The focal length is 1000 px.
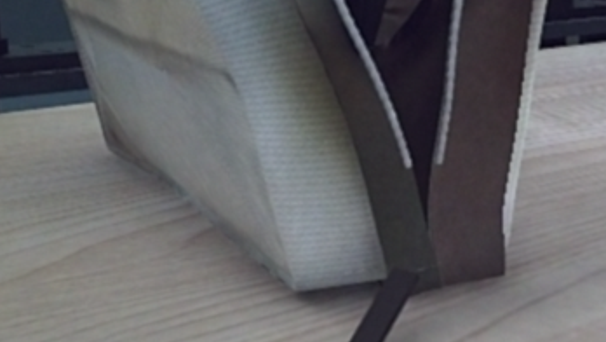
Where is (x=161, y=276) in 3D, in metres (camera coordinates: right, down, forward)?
(-0.033, 0.025, 0.239)

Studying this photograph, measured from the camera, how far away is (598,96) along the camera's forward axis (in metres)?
0.469

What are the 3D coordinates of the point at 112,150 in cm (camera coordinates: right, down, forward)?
(-7.0, -0.7, 37.3)

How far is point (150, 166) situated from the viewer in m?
0.339

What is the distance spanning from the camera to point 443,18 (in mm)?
200

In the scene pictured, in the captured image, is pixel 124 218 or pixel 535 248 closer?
pixel 535 248

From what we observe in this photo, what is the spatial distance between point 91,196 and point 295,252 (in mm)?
127

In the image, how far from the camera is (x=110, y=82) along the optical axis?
32.7 cm

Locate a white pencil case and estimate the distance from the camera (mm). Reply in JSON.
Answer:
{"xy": [202, 6], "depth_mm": 191}

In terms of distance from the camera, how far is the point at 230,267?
24.3 cm

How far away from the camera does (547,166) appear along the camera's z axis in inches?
13.06

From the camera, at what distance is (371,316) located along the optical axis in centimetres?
18.7

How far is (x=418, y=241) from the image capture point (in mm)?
213

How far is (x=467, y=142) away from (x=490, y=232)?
0.025 m

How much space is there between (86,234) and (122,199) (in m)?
0.037
